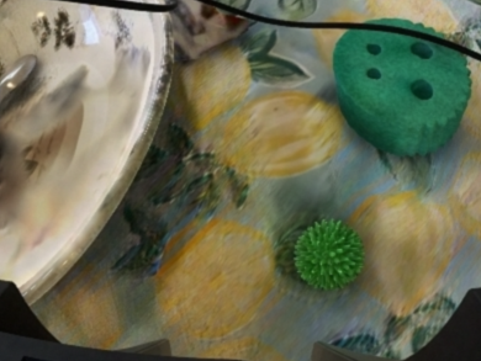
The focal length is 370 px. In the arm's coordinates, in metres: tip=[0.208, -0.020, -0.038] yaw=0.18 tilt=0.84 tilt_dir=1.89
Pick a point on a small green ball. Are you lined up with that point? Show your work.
Small green ball: at (316, 248)
Spot straight below the gripper: (256, 344)
Offset right in the picture ≈ 0.035 m
Offset up in the picture ≈ 0.051 m
Picture right, in the arm's axes = (cos(yaw), sin(yaw)) = (cos(0.18), sin(0.18)) = (0.984, 0.179)
Picture up, in the arm's axes = (-sin(yaw), cos(yaw)) = (-0.179, 0.984)
Move = offset right · picture right + offset up · picture up = 0.035 · (0.984, 0.179) + 0.051 · (-0.179, 0.984) = (0.025, 0.056) m
Goal = tip + move = (0.208, -0.020) + (0.025, 0.056) = (0.233, 0.036) m
Distance to move = √(0.025² + 0.056²) = 0.061 m
Lined up (within 0.02 m)? 0.061 ≥ 0.02, so no
